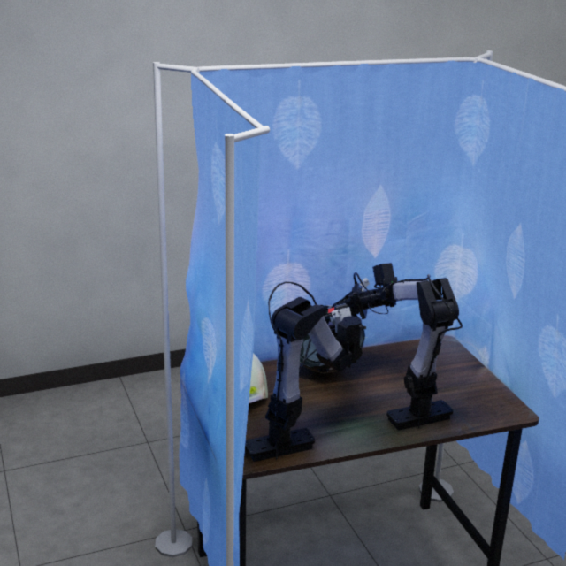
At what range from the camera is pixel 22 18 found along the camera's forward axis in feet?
11.24

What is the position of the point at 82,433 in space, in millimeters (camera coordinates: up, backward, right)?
(-666, -3786, -885)

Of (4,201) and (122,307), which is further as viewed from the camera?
(122,307)

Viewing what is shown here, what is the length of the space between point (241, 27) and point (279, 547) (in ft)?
7.19

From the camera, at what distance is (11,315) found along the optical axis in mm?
3907

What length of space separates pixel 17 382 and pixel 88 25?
1.68 meters

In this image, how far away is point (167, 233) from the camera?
4032 millimetres

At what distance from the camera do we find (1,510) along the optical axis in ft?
10.86

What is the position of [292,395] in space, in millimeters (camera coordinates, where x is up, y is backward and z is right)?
(-313, -2382, 26)

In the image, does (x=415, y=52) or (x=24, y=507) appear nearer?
(x=24, y=507)

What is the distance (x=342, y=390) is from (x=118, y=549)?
107.3 cm

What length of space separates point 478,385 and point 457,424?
26.0 cm

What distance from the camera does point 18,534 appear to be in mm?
3191

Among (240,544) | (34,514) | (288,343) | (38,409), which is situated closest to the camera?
(288,343)

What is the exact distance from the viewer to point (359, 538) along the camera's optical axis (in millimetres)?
3219

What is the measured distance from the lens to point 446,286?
2434 millimetres

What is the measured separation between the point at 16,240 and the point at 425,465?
2.00 metres

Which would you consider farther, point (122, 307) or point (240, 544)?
point (122, 307)

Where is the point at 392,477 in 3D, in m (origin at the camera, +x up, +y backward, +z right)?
(-0.806, -3.560, 0.454)

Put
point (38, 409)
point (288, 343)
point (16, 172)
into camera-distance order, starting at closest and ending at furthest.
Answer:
point (288, 343) → point (16, 172) → point (38, 409)

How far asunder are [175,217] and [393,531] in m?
1.73

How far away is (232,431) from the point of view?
6.662ft

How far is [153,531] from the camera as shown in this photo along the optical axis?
127.02 inches
